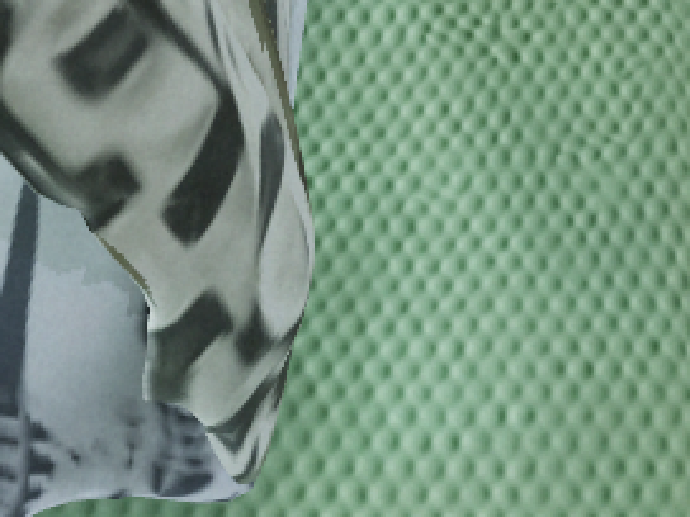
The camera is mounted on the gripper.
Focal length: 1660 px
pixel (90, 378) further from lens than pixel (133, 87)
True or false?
true

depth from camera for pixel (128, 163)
Close to 26.0 centimeters.

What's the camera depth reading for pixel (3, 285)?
Approximately 33.9 centimeters.

